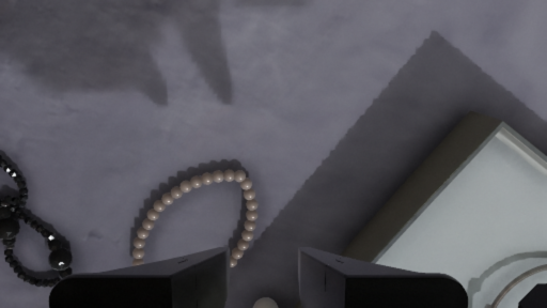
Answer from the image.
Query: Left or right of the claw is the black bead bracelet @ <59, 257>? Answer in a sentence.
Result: It's left for the black bead bracelet @ <59, 257>.
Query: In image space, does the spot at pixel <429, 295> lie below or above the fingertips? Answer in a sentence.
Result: In the photo, the spot at pixel <429, 295> is below the fingertips.
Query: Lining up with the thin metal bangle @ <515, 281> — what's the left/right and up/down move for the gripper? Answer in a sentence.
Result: Slide 12.1 cm right and 3.7 cm down.
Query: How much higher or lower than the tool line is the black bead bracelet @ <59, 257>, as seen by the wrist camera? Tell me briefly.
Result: A correction of 2.3 cm down.
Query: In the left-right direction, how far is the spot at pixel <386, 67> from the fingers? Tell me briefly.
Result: Roughly 5.5 cm right for the spot at pixel <386, 67>.
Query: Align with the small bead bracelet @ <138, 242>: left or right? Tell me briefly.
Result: From what I can see, left.
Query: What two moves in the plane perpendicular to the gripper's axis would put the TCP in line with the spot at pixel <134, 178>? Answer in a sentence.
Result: The in-plane displacement from the gripper axis to the spot at pixel <134, 178> amounts to 6.3 cm left and 1.3 cm up.
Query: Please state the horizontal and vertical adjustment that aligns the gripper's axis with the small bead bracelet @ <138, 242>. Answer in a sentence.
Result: Aligning the claw with the small bead bracelet @ <138, 242> in gripper coordinates takes 6.2 cm left and 1.7 cm down.
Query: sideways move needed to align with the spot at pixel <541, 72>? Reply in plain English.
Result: 12.6 cm right to line up with the spot at pixel <541, 72>.
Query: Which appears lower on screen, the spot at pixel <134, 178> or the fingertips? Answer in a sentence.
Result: The fingertips are lower in the picture.
